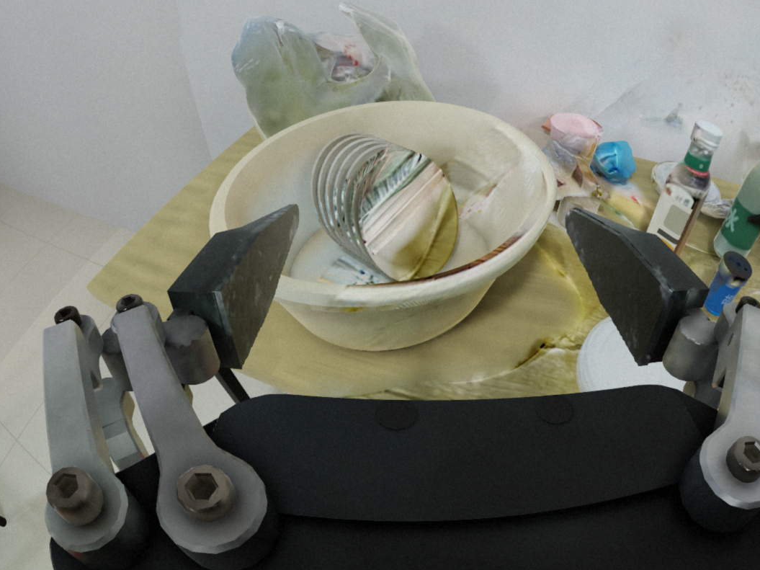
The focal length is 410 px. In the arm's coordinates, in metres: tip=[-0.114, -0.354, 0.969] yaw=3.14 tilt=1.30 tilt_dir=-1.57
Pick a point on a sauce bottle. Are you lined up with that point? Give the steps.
Sauce bottle: at (681, 195)
Going straight down, the gripper lands at: (410, 539)
Offset right in the picture ≈ 0.328 m
Offset up in the picture ≈ 0.247 m
Picture right, in the arm's axes = (cos(yaw), sin(yaw)) = (cos(3.14), sin(3.14)) = (-1.000, 0.002)
Picture up, in the arm's axes = (-sin(yaw), cos(yaw)) = (-0.002, -1.000)
Move = offset right · picture right + offset up · picture up = 0.328 · (-1.000, 0.002) + 0.247 · (-0.002, -1.000) = (-0.328, -0.246) m
Target = tip + move = (-0.114, -0.354) + (-0.328, -0.246) = (-0.442, -0.600) m
Distance to move = √((-0.328)² + (-0.246)²) = 0.410 m
Lined up (within 0.02 m)? 0.410 ≥ 0.02, so no
